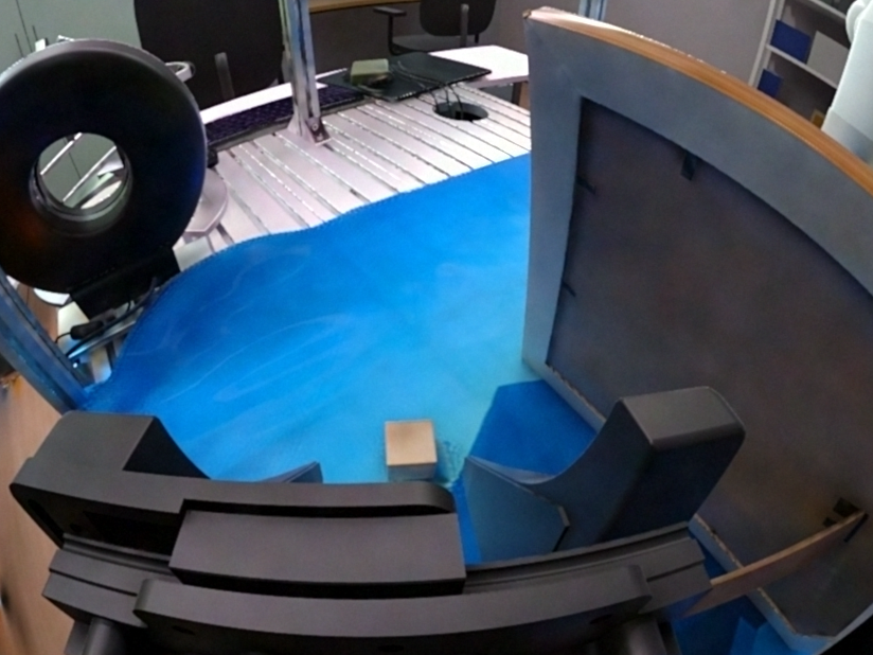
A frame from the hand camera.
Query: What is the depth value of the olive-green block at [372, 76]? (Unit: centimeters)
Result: 72.2 cm
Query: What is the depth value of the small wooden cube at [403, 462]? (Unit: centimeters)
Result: 24.3 cm
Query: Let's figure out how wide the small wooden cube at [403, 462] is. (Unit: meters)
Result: 0.030 m
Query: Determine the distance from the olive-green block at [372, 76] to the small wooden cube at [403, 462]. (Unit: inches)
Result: 29.1 in
